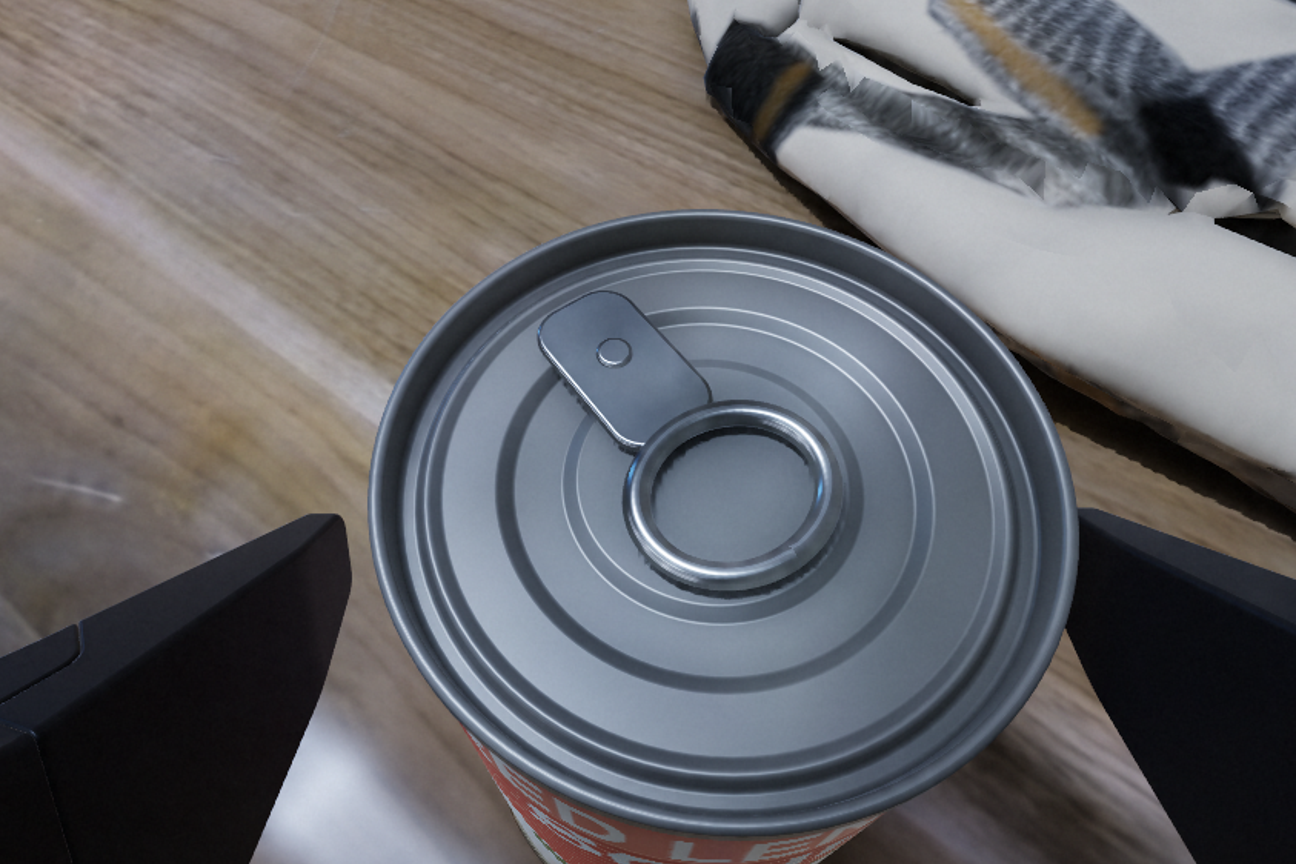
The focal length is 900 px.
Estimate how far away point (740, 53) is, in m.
0.260
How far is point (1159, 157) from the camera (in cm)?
20.3
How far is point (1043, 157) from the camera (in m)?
0.207
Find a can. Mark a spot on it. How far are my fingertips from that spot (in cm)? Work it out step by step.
Where the fingertips would meet: pixel (695, 552), depth ≈ 11.1 cm
Can: pixel (726, 466), depth ≈ 9.1 cm
Forward = object depth - fingertip depth = 9.1 - 11.1 = -2.0 cm
Right of the fingertips ≈ 0.1 cm
Down from the fingertips ≈ -1.2 cm
Straight-line distance = sqrt(forward^2 + right^2 + down^2) = sqrt((-2.0)^2 + 0.1^2 + (-1.2)^2) = 2.3 cm
